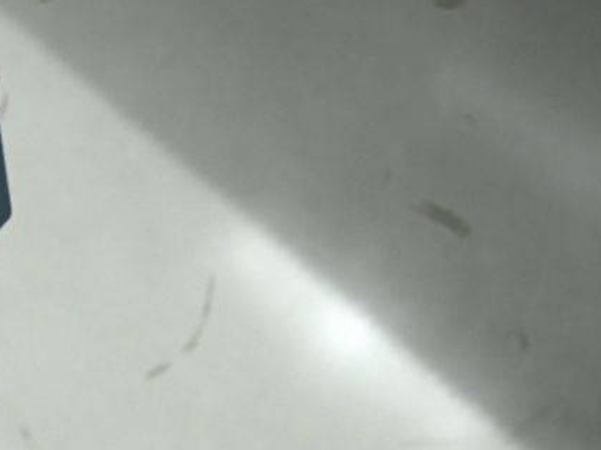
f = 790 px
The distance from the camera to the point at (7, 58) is 789 millimeters.
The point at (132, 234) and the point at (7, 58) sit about 238 millimeters from each other.
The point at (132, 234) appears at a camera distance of 703 millimeters.
